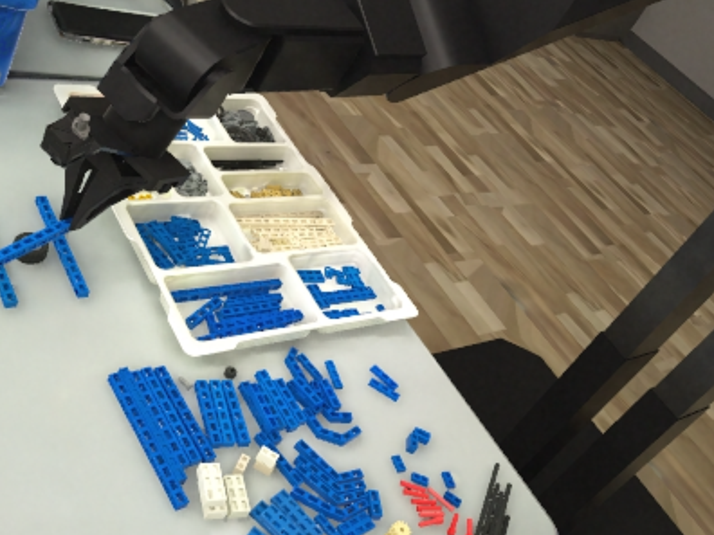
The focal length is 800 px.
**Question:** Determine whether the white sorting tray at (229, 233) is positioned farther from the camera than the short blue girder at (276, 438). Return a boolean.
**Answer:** true

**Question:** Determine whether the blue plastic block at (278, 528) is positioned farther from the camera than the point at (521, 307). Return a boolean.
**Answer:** false

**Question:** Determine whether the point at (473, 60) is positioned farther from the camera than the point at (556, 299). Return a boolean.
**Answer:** false

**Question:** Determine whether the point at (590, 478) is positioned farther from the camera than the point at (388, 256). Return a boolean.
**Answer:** false

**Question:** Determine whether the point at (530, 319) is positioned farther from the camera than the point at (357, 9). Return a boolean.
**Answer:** true

